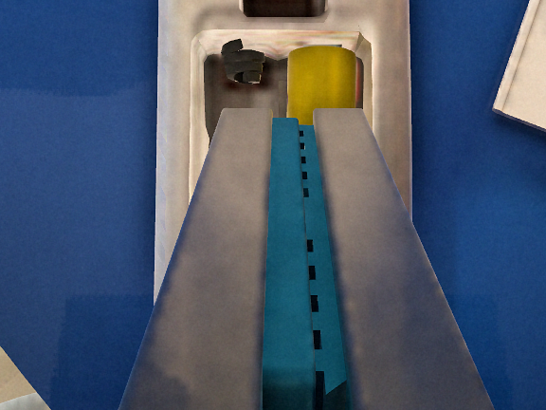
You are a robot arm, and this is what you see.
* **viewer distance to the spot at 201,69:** 0.107 meters
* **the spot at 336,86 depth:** 0.099 meters
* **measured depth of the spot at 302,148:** 0.074 meters
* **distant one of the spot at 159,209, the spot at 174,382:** The spot at 159,209
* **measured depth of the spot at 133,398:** 0.036 meters
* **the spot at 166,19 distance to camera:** 0.100 meters
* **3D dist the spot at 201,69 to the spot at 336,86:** 0.022 meters
